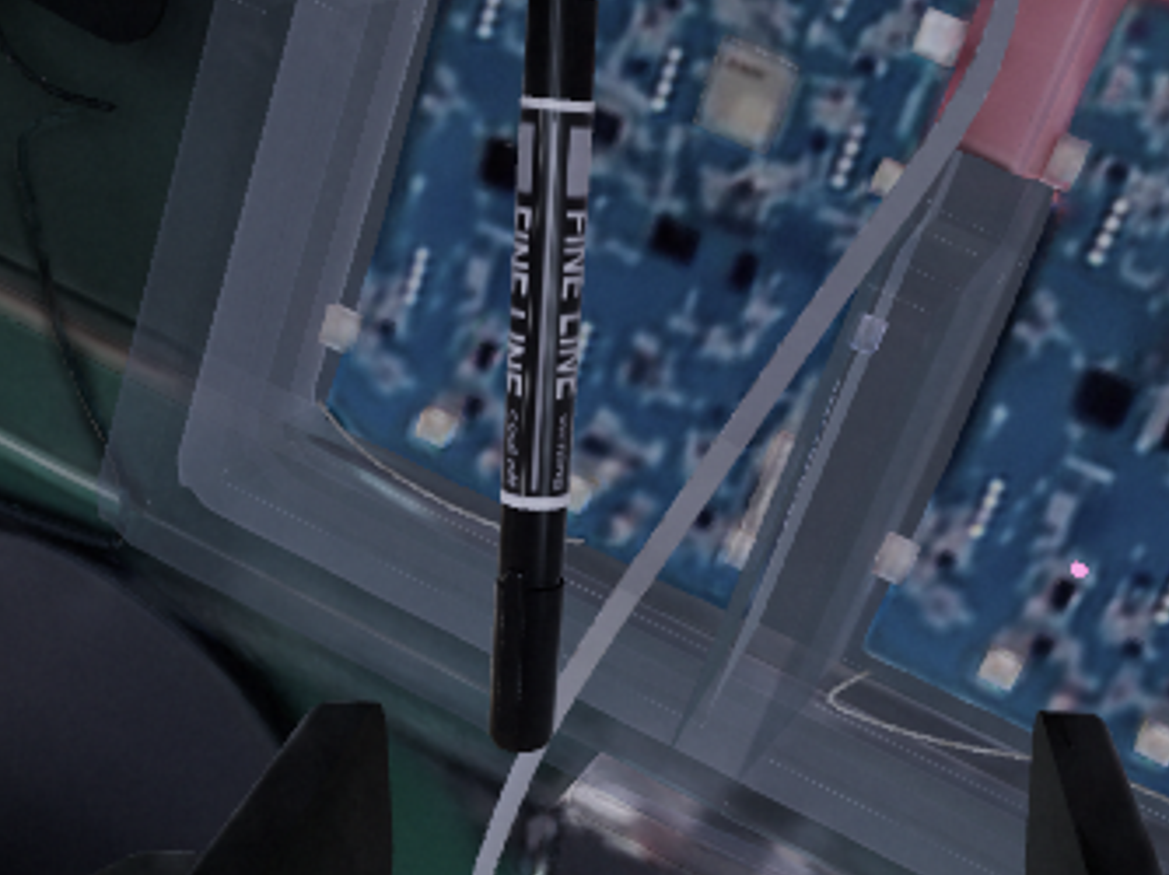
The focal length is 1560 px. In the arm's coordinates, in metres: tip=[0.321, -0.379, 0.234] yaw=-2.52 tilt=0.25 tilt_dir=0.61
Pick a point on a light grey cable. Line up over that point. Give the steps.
Light grey cable: pixel (946, 138)
Where the gripper would land: (968, 402)
Gap right in the picture: about 0.003 m
Gap up in the picture: about 0.057 m
Picture right, in the arm's axes = (cos(yaw), sin(yaw)) = (cos(-2.52), sin(-2.52)) = (-0.813, -0.582)
Picture up, in the arm's axes = (-sin(yaw), cos(yaw)) = (0.582, -0.813)
Move = gap right * picture right + gap up * picture up = 0.003 * (-0.813, -0.582) + 0.057 * (0.582, -0.813) = (0.031, -0.048) m
New position = tip + move = (0.321, -0.379) + (0.031, -0.048) = (0.352, -0.427) m
Length of the move = sqrt(0.031^2 + (-0.048)^2) = 0.057 m
Lined up already (within 0.02 m)? 0.057 >= 0.02, so no
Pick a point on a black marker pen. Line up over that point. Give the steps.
Black marker pen: pixel (547, 442)
Where the gripper would land: (968, 402)
Gap right in the picture: about -0.042 m
Gap up in the picture: about 0.017 m (measured in the arm's xy plane; from this camera angle, the point appears below the landing spot)
Picture right, in the arm's axes = (cos(yaw), sin(yaw)) = (cos(-2.52), sin(-2.52)) = (-0.813, -0.582)
Picture up, in the arm's axes = (-sin(yaw), cos(yaw)) = (0.582, -0.813)
Move = gap right * picture right + gap up * picture up = -0.042 * (-0.813, -0.582) + 0.017 * (0.582, -0.813) = (0.044, 0.011) m
New position = tip + move = (0.321, -0.379) + (0.044, 0.011) = (0.365, -0.368) m
Length of the move = sqrt(0.044^2 + 0.011^2) = 0.045 m
Lined up already (within 0.02 m)? 0.045 >= 0.02, so no
